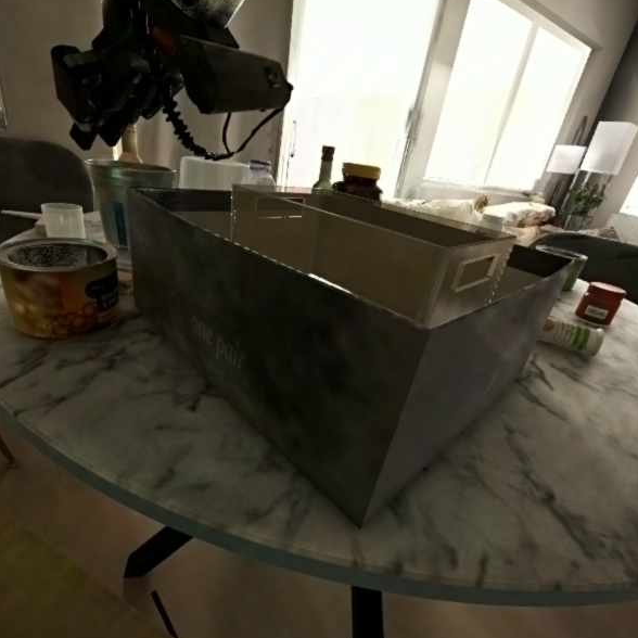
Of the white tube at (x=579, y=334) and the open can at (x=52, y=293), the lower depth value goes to the open can.
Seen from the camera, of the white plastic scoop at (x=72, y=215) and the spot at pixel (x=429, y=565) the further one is the white plastic scoop at (x=72, y=215).
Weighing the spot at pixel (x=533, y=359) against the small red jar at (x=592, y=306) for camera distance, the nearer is the spot at pixel (x=533, y=359).
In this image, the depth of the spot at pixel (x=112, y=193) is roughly 39cm.
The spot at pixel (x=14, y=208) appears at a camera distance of 128cm.
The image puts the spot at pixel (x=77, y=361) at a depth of 27cm.
